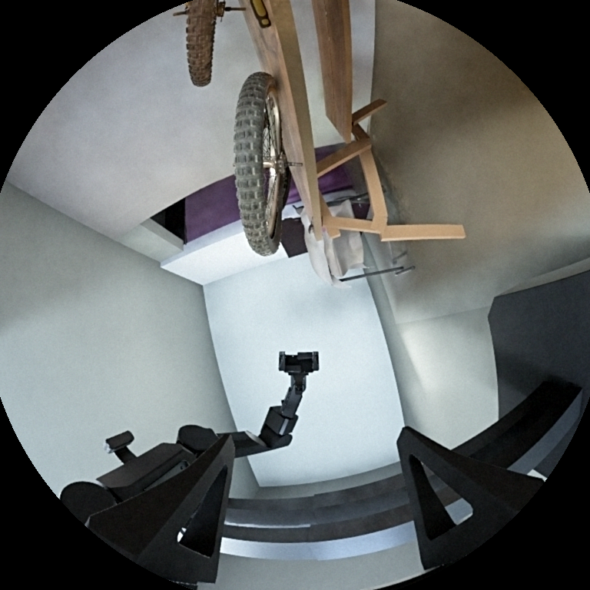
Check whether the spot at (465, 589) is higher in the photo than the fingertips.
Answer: no
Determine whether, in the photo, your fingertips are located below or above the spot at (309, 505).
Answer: above
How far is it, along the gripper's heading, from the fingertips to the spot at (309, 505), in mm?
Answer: 107 mm
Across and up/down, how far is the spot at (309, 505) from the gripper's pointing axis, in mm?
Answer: right by 18 mm, down by 381 mm
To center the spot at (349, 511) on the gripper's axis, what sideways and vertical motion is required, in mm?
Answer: right by 93 mm, down by 379 mm
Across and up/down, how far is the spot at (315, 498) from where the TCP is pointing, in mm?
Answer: right by 30 mm, down by 382 mm
